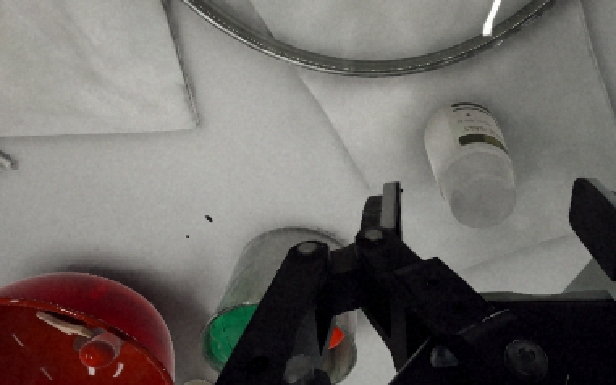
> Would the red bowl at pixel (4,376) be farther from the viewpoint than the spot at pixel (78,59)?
yes
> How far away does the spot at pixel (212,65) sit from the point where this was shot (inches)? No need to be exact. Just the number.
9
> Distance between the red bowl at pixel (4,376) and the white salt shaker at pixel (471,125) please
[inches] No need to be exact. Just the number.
16
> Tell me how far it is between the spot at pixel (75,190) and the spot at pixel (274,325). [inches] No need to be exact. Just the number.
10
